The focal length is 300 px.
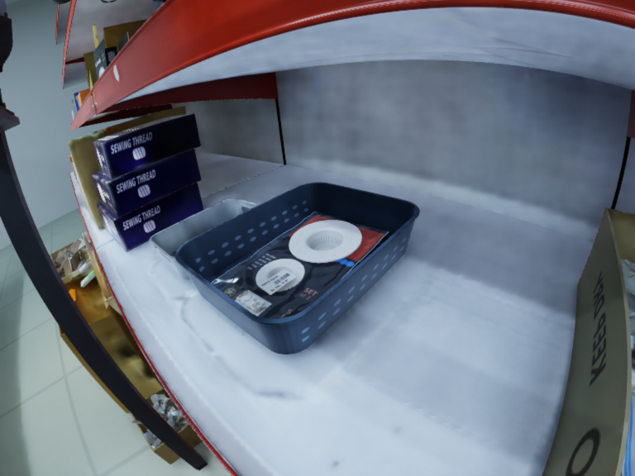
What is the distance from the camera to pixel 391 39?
0.223 meters

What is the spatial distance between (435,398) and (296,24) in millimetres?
302

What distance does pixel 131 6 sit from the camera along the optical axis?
0.607m

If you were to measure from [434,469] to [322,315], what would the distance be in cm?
18.7

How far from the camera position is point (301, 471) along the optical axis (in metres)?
0.197

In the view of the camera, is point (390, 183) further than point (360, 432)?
Yes

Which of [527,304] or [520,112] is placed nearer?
[527,304]

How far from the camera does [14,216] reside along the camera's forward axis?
0.912ft

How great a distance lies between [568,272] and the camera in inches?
14.20

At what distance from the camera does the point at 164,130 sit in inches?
21.07

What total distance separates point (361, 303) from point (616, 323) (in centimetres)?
28.8

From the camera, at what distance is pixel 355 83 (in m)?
0.645

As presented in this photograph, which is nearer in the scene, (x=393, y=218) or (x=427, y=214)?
(x=393, y=218)

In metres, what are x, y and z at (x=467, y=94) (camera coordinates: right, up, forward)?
(0.288, 0.275, 0.488)

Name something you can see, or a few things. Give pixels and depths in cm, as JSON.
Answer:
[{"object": "cardboard box", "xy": [589, 413], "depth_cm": 13.3}, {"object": "thread box", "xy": [136, 148], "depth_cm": 50.4}]

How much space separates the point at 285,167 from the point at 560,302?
2.636 ft

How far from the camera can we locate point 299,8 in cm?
9.8

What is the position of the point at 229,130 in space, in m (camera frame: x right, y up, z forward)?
(-0.340, 0.416, 1.087)
